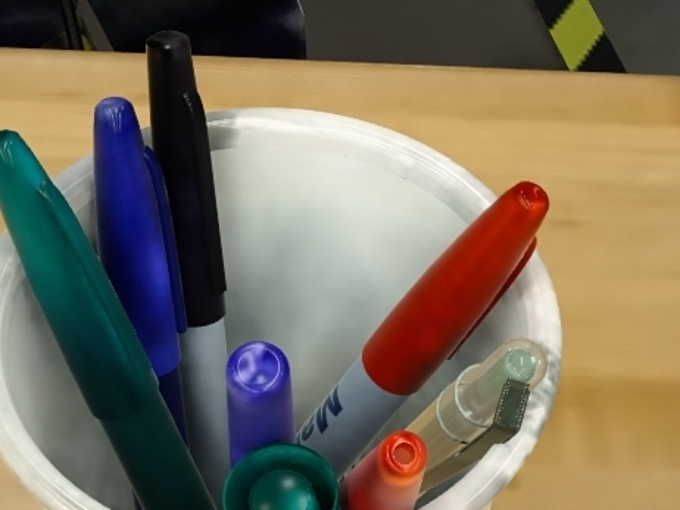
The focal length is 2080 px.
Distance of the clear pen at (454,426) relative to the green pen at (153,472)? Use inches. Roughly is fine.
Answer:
2 inches
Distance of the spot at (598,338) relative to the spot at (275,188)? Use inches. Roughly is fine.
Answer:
6 inches
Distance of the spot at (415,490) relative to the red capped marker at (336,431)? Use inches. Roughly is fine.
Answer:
3 inches
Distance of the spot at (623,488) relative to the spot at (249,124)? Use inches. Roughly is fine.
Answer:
6 inches
